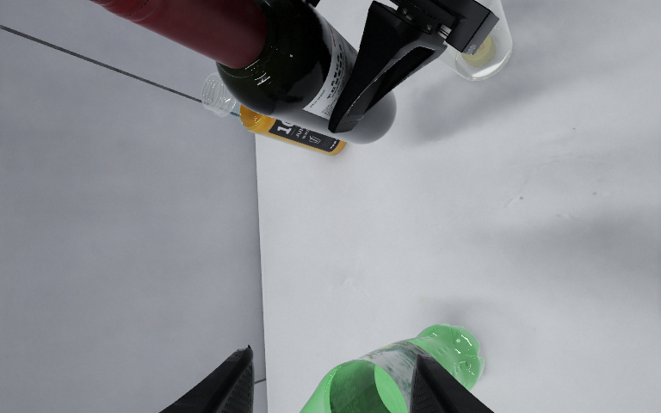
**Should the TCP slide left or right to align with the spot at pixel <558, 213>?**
Right.

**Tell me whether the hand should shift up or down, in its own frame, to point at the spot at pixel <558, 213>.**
Up.

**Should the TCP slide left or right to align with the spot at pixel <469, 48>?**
Right.

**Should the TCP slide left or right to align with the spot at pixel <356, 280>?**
Right.

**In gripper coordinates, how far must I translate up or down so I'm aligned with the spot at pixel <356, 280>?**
Down: 8.5 cm.

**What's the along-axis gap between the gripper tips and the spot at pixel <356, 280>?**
30.4 cm.

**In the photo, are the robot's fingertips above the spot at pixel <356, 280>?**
No.

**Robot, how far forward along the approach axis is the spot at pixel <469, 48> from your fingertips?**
6.7 cm.

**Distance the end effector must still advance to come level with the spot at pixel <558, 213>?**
19.6 cm.

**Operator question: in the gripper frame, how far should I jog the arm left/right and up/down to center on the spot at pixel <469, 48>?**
Right: 6.2 cm; up: 11.9 cm.

